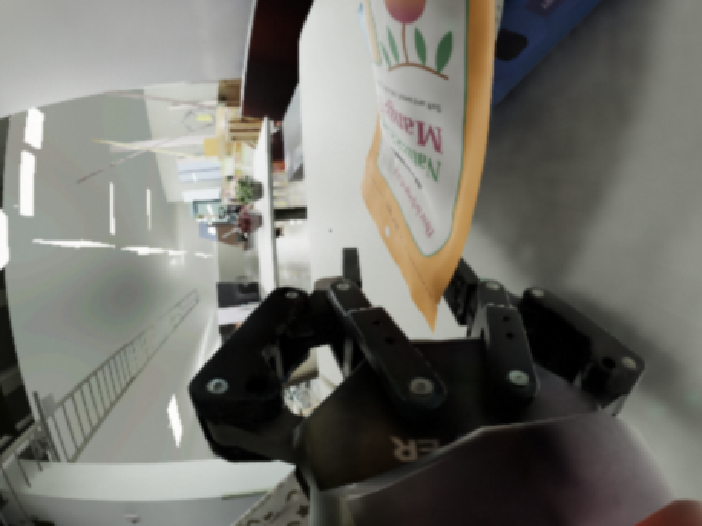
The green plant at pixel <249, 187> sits 142.6 centimetres from the camera.
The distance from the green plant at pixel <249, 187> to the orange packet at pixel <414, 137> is 139.9 centimetres.
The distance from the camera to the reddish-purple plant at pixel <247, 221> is 155.5 centimetres.
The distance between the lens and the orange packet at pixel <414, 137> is 13.6 centimetres.
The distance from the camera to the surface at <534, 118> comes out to 14.3 centimetres.
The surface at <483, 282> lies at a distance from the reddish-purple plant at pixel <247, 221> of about 153.7 centimetres.
